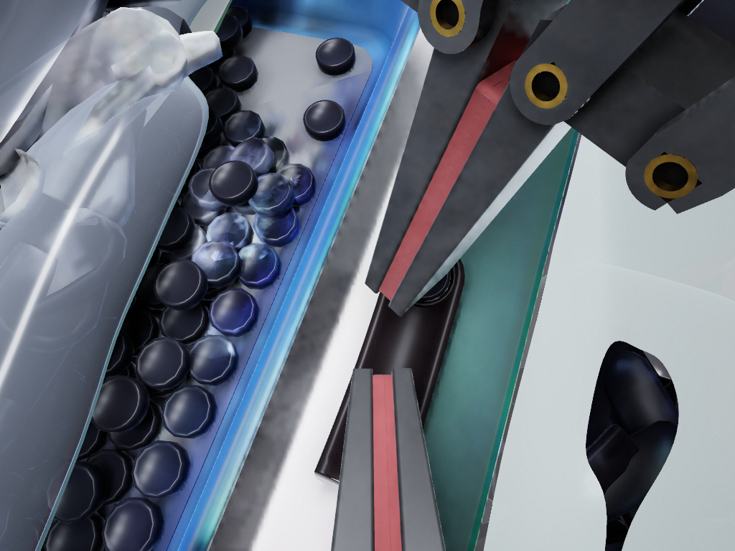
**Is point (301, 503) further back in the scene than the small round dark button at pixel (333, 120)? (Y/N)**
N.

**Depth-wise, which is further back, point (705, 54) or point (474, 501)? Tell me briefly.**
Probably point (474, 501).

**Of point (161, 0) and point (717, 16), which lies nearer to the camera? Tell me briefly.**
Looks like point (161, 0).

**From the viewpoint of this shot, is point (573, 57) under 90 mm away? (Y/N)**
Y.

